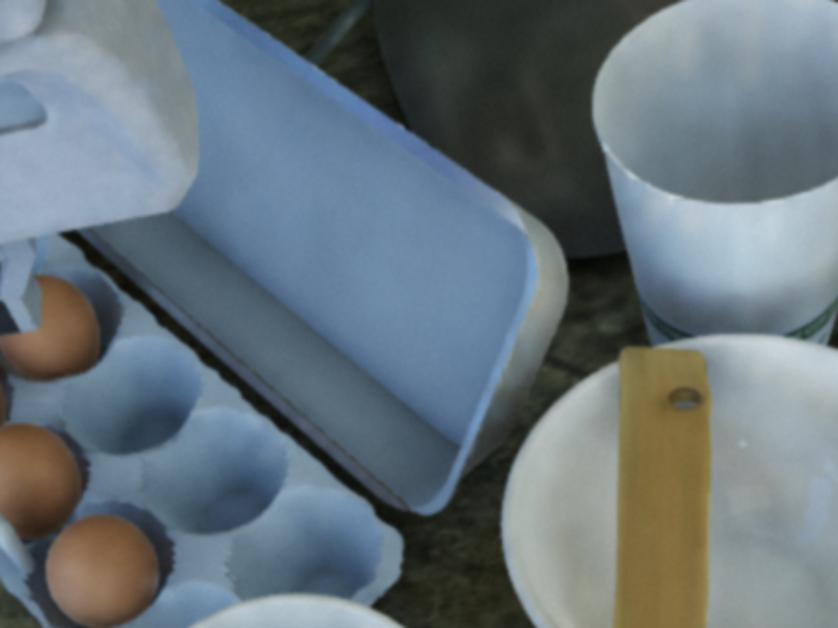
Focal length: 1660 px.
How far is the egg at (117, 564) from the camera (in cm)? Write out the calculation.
True span ≈ 3.6 cm
Edges: (50, 588), (156, 552)
Apparent span = √((156 − 50)² + (588 − 552)²) = 112 px
Distance from the camera = focal length × true span / apparent span = 1660 × 3.6 / 112 = 53.4 cm
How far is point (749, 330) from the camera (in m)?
0.523
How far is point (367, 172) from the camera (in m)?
0.549
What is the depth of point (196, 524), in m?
0.578
